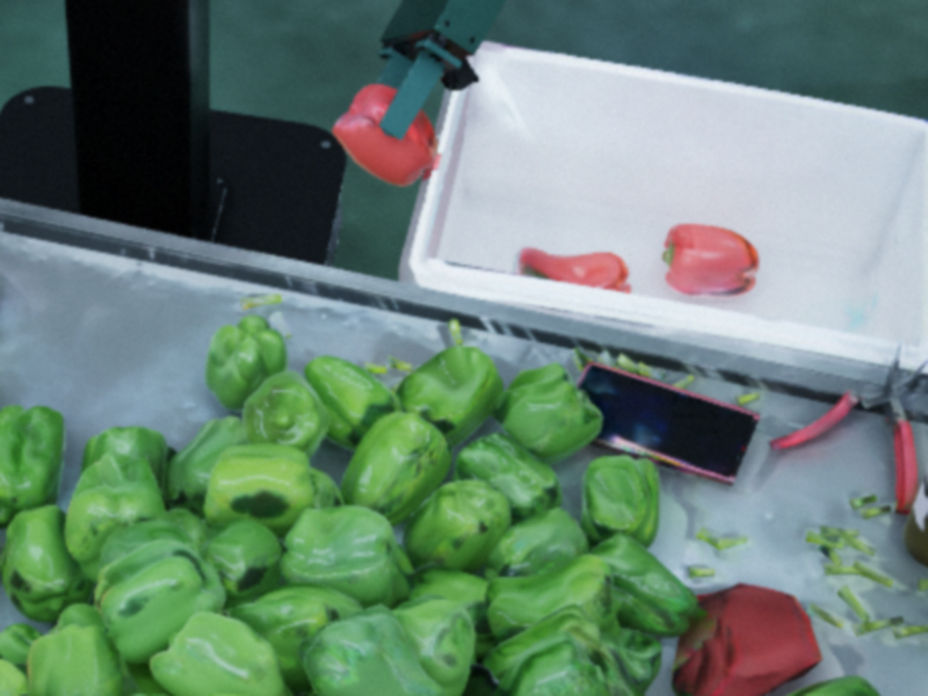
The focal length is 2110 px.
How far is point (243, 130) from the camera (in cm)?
279.4
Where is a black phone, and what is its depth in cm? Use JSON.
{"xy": [655, 430], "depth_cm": 197.8}
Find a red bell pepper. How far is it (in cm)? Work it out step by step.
Pixel: (374, 155)
Endpoints: (351, 107), (430, 168)
Size in pixels = √((430 - 351)² + (168 - 107)²) = 100 px
True size ≈ 8.9 cm
Depth = focal length · true size / size in pixels = 2110 · 8.9 / 100 = 187.8 cm
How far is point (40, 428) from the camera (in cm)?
190.0
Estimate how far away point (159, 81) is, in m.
2.379
